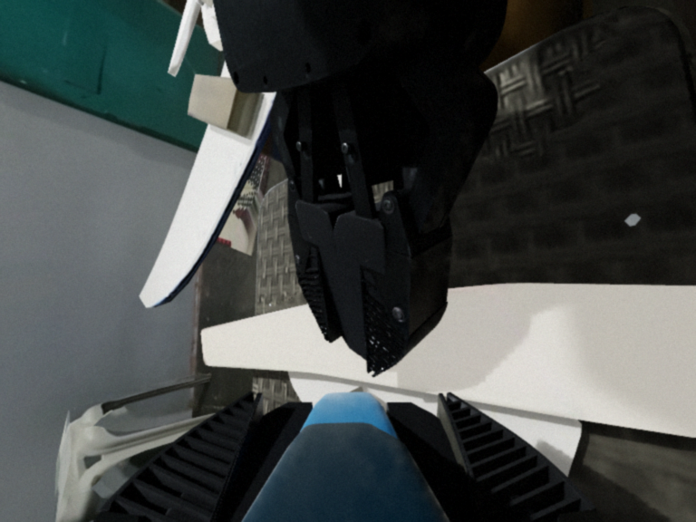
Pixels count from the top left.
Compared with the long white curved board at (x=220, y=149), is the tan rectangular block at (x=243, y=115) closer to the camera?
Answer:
yes
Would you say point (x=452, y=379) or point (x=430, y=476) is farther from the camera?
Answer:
point (x=452, y=379)
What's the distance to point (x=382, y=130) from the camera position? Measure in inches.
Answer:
4
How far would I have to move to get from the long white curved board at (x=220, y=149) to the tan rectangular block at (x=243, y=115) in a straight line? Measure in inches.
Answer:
4
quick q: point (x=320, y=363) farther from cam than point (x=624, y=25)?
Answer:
yes
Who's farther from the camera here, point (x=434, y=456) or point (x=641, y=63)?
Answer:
point (x=641, y=63)
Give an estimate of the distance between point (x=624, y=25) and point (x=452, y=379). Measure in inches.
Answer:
7
